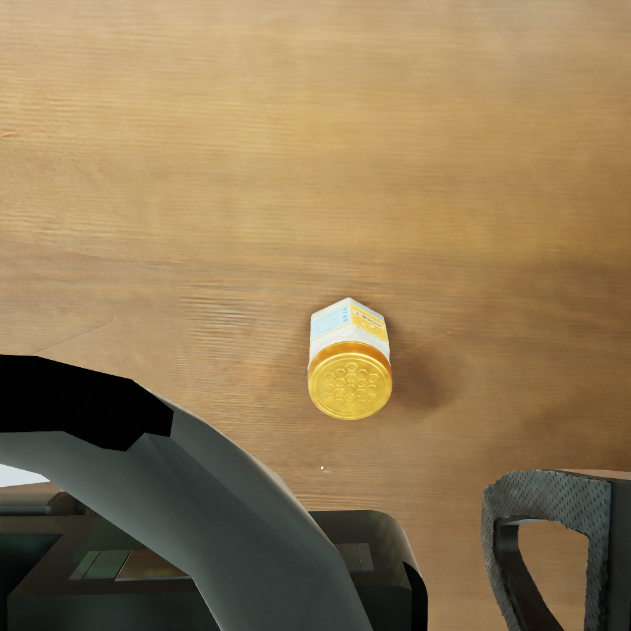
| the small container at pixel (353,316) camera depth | 282 mm. |
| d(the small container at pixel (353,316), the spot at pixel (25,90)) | 178 mm. |
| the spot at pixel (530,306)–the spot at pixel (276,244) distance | 136 mm. |
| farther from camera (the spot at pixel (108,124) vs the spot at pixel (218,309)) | The spot at pixel (218,309). |
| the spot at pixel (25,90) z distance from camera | 253 mm. |
